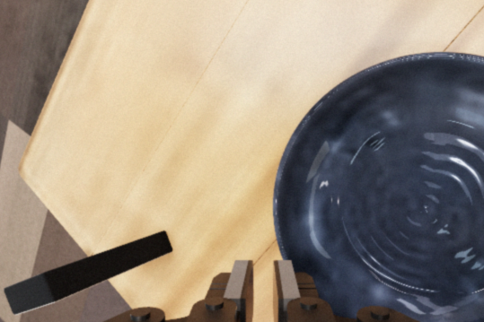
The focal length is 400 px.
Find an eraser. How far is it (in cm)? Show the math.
Pixel: (118, 262)
Edges: (83, 258), (94, 285)
Size in the image = √((94 − 83)² + (285 − 258)²) = 29 px
Actual size ≈ 2.4 cm
Distance from the camera = focal length × actual size ÷ size in the image = 400 × 2.4 ÷ 29 = 33.1 cm
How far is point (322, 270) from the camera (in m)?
0.31
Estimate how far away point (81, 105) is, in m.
0.43
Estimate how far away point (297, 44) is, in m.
0.32
